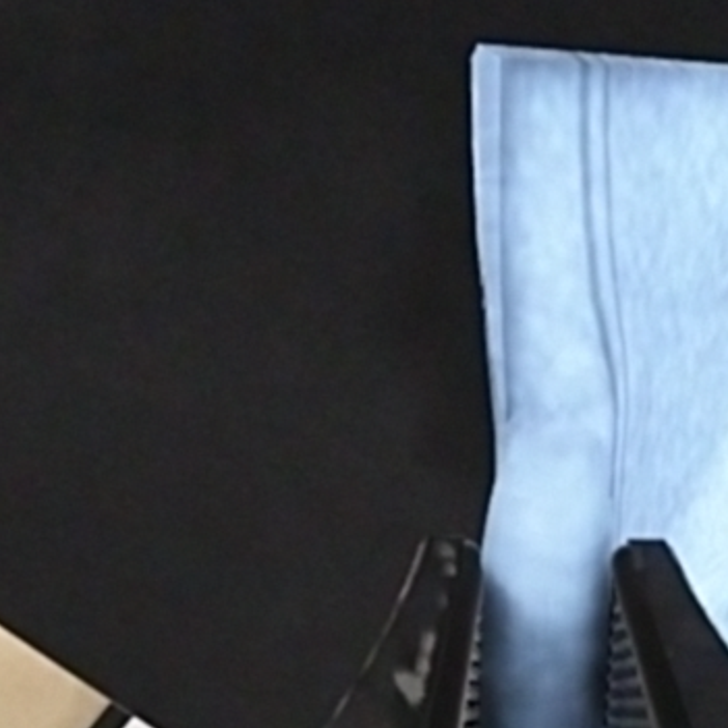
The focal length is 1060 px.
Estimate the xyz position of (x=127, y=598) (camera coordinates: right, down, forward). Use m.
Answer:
(-0.066, 0.067, 0.310)

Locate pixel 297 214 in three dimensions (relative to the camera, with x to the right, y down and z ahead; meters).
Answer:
(-0.016, -0.039, 0.283)

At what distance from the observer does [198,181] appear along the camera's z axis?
285mm

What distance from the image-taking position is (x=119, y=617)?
312 mm

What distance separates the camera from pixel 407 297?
28.3 cm

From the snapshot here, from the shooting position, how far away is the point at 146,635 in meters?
0.312

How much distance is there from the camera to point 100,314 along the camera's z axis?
0.295 m

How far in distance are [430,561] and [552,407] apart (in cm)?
2.1

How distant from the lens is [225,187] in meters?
0.284

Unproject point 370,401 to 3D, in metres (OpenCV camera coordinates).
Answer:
(0.002, 0.010, 0.290)

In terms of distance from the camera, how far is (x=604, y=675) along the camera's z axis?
10.0 centimetres

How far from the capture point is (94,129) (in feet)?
0.936

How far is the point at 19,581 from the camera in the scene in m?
0.313
